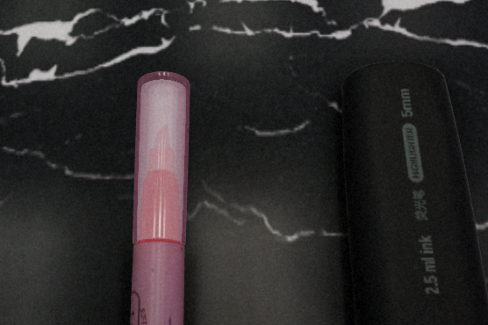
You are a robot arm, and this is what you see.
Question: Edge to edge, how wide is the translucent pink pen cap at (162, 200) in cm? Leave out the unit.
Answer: 1.2

